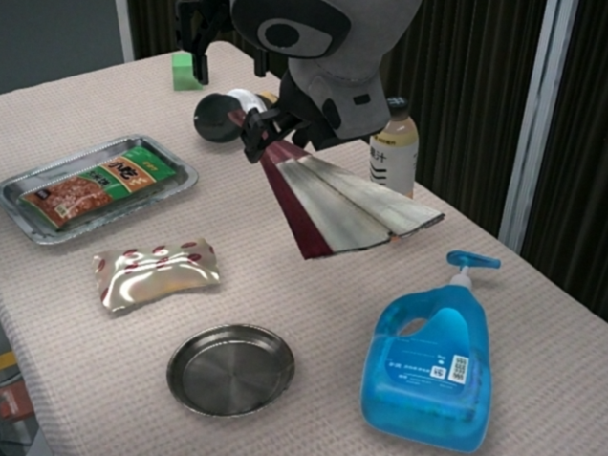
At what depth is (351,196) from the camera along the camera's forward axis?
92.1cm

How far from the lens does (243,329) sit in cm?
93.9

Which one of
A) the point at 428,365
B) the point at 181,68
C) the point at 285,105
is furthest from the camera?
the point at 181,68

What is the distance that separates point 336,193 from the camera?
3.013 ft

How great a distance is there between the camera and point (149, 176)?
3.882 feet

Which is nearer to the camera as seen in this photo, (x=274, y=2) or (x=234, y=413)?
(x=274, y=2)

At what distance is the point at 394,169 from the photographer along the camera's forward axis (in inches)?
40.00

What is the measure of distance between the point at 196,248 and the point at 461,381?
399 mm

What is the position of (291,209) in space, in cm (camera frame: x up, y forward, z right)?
(2.1, 89.3, -1.5)

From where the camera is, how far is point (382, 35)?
74.9cm

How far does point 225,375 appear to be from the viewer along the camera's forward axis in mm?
895

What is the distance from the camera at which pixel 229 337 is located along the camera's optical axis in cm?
93.8

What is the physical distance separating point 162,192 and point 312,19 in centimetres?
51.0

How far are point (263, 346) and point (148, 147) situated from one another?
0.474 metres

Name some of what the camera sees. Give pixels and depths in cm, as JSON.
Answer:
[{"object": "shiny packet", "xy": [160, 269], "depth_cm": 99.0}, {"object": "snack bag", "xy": [112, 178], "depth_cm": 116.1}, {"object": "plate", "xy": [249, 379], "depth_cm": 89.0}, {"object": "blue detergent bottle", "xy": [411, 383], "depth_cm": 80.3}]

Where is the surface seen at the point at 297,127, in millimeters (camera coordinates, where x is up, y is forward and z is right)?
(117, 916, -7)

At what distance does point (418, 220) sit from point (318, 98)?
7.00 inches

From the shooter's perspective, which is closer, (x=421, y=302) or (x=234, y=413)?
(x=234, y=413)
